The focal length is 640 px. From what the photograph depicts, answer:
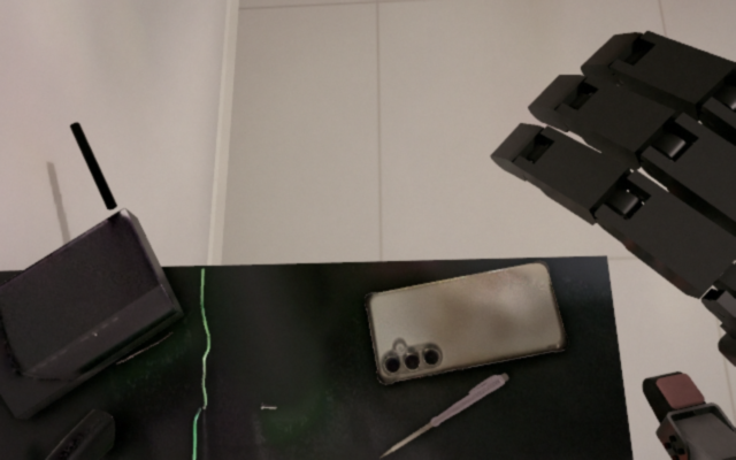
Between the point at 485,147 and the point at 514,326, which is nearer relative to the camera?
the point at 514,326

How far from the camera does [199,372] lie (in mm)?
596

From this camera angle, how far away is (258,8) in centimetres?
171.5

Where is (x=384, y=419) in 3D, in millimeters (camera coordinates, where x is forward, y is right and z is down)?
(572, 15, 169)

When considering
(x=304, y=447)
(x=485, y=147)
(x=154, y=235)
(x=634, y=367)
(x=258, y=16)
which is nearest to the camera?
(x=304, y=447)

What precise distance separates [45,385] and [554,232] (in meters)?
1.149

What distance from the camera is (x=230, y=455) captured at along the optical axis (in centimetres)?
57.1

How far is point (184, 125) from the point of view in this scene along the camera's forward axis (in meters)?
1.300

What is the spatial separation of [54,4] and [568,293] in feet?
2.372

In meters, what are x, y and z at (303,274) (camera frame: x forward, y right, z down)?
(0.620, -0.063, 0.043)

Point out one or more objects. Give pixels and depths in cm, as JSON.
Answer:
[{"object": "phone", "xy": [399, 327], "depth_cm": 58.6}, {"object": "black box", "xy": [121, 308], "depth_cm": 58.6}, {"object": "screwdriver", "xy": [484, 389], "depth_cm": 56.6}]

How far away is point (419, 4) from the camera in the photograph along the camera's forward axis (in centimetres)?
168.5

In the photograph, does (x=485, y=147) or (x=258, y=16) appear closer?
(x=485, y=147)

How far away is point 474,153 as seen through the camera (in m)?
1.540

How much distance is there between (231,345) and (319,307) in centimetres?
8.9

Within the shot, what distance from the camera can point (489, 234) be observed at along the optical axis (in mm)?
1474

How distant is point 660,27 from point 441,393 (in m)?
1.402

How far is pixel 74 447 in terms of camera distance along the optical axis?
52.5 centimetres
